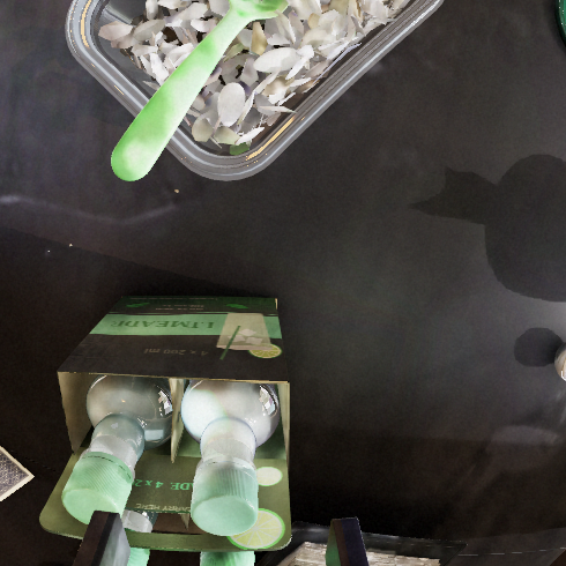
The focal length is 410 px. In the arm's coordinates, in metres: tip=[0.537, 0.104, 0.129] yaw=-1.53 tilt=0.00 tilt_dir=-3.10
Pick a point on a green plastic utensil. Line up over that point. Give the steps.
Green plastic utensil: pixel (138, 150)
Spot straight below the gripper: (234, 384)
Error right in the image ≈ -0.046 m
Error up in the image ≈ 0.107 m
Image right, in the arm's axes = (cos(yaw), sin(yaw)) = (cos(-1.53), sin(-1.53)) = (0.041, -0.999)
Image up, in the arm's axes = (-sin(yaw), cos(yaw)) = (0.999, 0.041)
Move = error right * image right + error up * image up = -0.046 * (0.041, -0.999) + 0.107 * (0.999, 0.041) = (0.105, 0.050) m
Target = tip + move = (0.537, 0.104) + (0.105, 0.050) = (0.642, 0.154) m
Distance to move = sqrt(0.105^2 + 0.050^2) = 0.116 m
Lined up already (within 0.02 m)? 0.116 >= 0.02, so no
